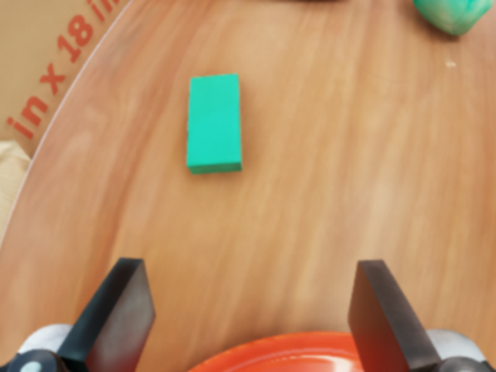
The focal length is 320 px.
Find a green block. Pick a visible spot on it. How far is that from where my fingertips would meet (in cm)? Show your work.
Where the fingertips would meet: pixel (250, 280), depth ~ 8.8 cm
Green block: pixel (217, 135), depth ~ 17.2 cm
Forward = object depth - fingertip depth = 17.2 - 8.8 = 8.4 cm
Right of the fingertips ~ -2.2 cm
Down from the fingertips ~ -5.8 cm
Straight-line distance = sqrt(forward**2 + right**2 + down**2) = sqrt(8.4**2 + (-2.2)**2 + (-5.8)**2) = 10.4 cm
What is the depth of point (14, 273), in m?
0.165
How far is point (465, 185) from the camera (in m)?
0.177
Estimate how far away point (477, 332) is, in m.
0.153
